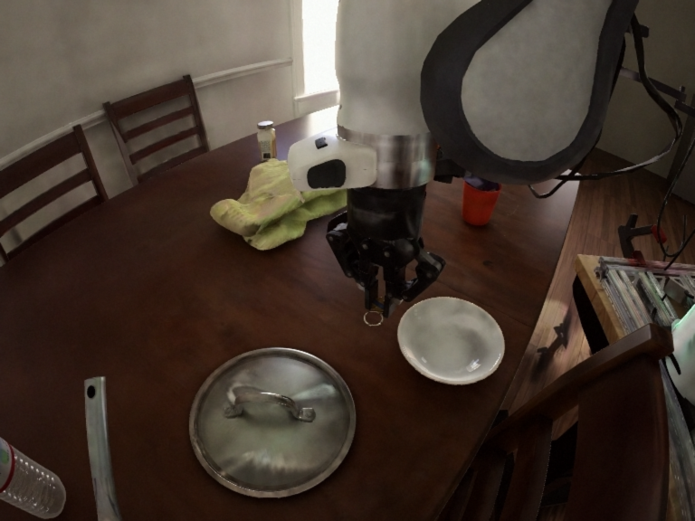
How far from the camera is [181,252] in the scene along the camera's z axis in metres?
0.59

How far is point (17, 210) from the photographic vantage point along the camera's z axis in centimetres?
68.2

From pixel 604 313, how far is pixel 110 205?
3.638 feet

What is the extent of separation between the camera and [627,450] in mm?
160

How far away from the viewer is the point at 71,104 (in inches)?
36.90

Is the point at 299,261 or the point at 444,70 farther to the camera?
the point at 299,261

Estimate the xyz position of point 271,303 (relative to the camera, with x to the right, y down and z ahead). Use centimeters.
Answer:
(-11.1, 6.3, 49.7)

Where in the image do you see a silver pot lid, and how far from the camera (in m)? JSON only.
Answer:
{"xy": [265, 448], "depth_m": 0.318}

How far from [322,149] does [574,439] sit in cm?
64.5

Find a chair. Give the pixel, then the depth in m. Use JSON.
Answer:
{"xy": [618, 476], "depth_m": 0.152}

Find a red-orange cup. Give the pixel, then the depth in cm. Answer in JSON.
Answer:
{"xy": [483, 202], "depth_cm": 60.7}

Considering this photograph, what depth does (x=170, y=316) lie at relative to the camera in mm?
473

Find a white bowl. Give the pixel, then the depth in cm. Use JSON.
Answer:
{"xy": [445, 329], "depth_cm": 44.8}

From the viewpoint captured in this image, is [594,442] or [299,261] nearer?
[594,442]

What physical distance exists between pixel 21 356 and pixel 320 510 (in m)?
0.54

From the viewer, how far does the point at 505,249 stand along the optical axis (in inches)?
23.49

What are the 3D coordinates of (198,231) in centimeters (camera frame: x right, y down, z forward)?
(-29.8, -5.9, 64.7)

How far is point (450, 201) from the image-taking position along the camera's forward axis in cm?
73.0

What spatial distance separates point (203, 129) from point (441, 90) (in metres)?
1.49

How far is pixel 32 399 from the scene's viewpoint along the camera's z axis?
1.078 feet

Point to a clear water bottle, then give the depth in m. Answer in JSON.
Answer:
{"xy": [48, 496], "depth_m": 0.207}

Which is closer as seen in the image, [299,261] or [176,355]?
[176,355]
